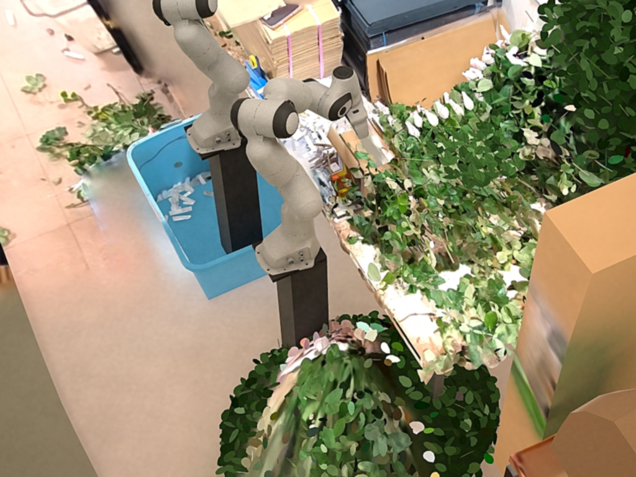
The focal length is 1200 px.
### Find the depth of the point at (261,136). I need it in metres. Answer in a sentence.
I'd estimate 3.63 meters.

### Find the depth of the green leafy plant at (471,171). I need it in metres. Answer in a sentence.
I'd estimate 4.19 meters.

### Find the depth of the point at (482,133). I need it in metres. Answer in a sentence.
I'd estimate 4.29 meters.

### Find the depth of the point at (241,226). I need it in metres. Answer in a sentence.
I'd estimate 4.85 meters.

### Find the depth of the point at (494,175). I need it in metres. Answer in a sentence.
I'd estimate 4.19 meters.

